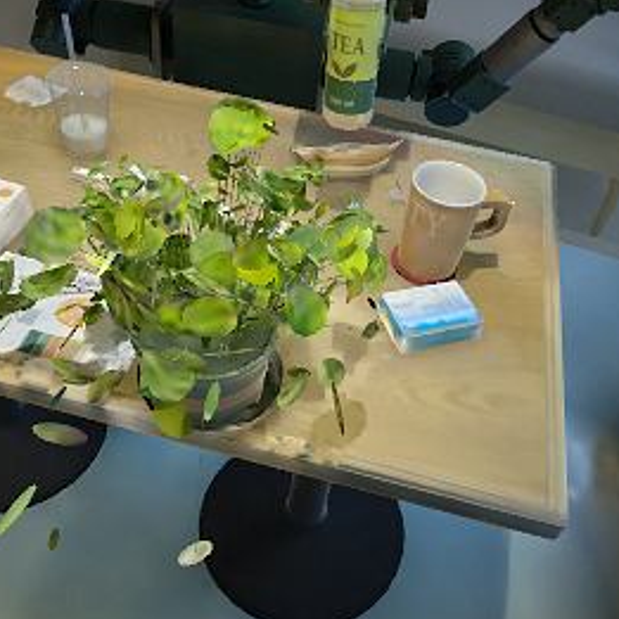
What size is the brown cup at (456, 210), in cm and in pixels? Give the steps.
Real span: about 14.1 cm
Edge pixels: (439, 279), (467, 168)
Span in the image = sqrt((467 - 439)^2 + (279 - 168)^2) = 114 px
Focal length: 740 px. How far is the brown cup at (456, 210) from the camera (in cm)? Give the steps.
Distance = focal length * real span / span in the image = 740 * 14.1 / 114 = 91.5 cm
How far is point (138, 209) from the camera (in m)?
0.549
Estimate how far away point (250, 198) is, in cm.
66.2
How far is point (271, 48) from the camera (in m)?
1.296
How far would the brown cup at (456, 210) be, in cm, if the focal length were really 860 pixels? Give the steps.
Distance = focal length * real span / span in the image = 860 * 14.1 / 114 = 106.4 cm
